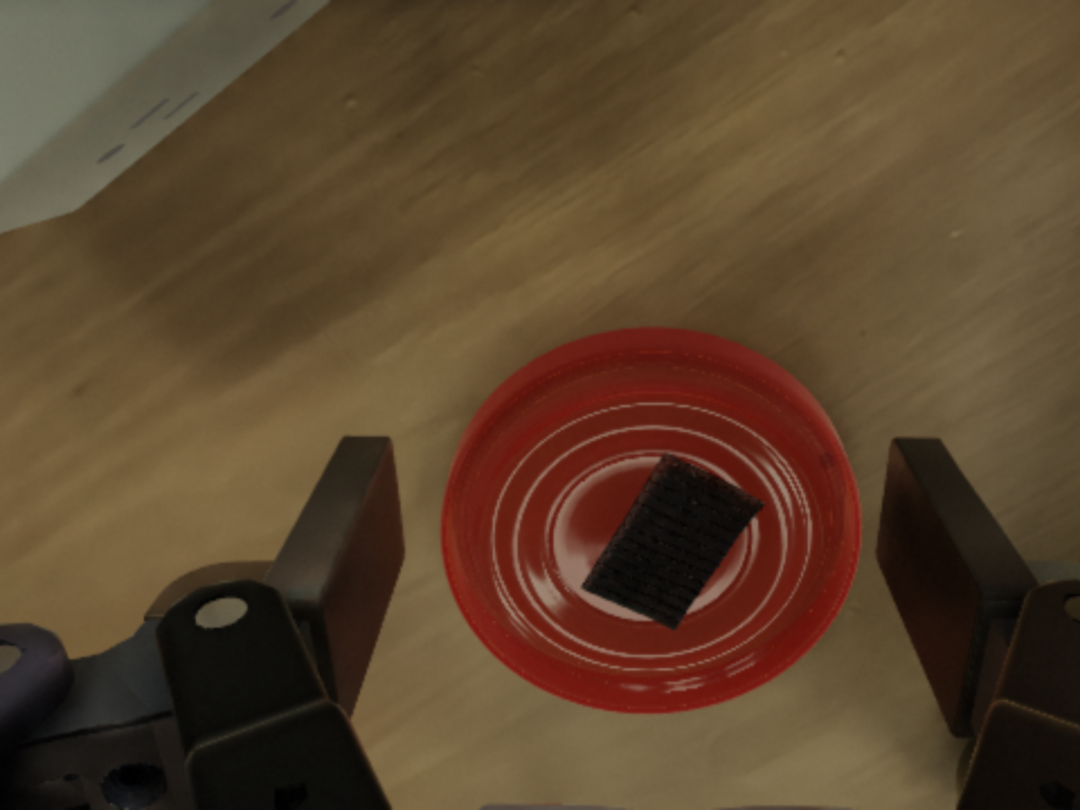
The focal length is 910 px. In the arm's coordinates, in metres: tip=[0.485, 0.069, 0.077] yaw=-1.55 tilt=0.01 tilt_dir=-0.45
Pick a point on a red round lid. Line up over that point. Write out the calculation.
Red round lid: pixel (615, 572)
Where the gripper would land: (632, 373)
Error right in the image ~ -0.003 m
Error up in the image ~ -0.050 m
Image right, in the arm's axes = (cos(yaw), sin(yaw)) = (cos(-1.55), sin(-1.55)) = (0.021, -1.000)
Image up, in the arm's axes = (-sin(yaw), cos(yaw)) = (1.000, 0.021)
Move = error right * image right + error up * image up = -0.003 * (0.021, -1.000) + (-0.050) * (1.000, 0.021) = (-0.050, 0.002) m
New position = tip + move = (0.485, 0.069) + (-0.050, 0.002) = (0.435, 0.071) m
Distance to move = sqrt((-0.050)**2 + 0.002**2) = 0.050 m
Lined up to begin with (within 0.02 m)? 0.050 >= 0.02, so no
